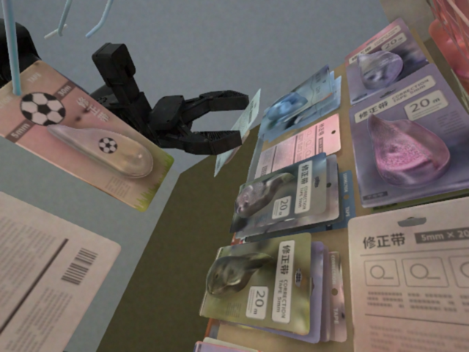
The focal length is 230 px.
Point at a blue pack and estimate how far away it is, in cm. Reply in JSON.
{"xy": [270, 119], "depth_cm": 47.4}
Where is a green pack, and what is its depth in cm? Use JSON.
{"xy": [256, 268], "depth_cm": 24.8}
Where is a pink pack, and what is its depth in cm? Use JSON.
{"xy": [61, 107], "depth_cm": 22.4}
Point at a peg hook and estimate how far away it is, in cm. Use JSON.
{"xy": [6, 7], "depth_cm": 13.1}
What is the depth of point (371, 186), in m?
0.20
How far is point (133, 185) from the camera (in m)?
0.25
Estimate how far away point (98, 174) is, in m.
0.23
